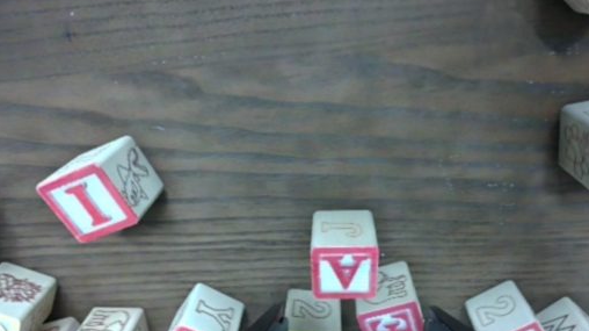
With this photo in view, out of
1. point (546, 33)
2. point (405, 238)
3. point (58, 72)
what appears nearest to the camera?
point (546, 33)

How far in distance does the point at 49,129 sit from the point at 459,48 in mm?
185

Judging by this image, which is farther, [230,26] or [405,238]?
[405,238]

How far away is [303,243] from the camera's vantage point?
8.23 inches

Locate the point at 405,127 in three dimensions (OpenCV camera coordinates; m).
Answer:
(0.051, -0.017, 0.178)

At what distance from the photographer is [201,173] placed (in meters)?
0.196

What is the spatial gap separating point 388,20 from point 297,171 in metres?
0.078

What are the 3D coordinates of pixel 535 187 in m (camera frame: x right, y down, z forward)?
(0.118, 0.011, 0.184)

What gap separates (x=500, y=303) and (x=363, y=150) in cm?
11.2

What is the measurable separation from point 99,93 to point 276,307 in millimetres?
120

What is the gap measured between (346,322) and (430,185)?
3.91 inches

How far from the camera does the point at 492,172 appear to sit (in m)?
0.183

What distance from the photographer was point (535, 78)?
0.536ft

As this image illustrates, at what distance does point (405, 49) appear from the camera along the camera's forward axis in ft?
0.537

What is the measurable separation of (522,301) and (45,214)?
0.247m

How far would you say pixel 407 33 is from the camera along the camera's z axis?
6.33 inches

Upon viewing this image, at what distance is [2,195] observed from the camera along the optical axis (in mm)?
211

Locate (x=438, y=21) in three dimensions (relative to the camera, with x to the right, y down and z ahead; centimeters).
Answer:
(5.9, -5.8, 15.8)

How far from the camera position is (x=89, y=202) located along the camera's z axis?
0.171 meters

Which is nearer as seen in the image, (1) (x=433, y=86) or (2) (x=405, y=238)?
(1) (x=433, y=86)

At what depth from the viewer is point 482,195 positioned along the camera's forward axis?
18.9cm

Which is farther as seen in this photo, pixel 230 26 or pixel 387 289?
pixel 387 289

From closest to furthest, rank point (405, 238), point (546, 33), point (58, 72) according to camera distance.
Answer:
point (546, 33)
point (58, 72)
point (405, 238)
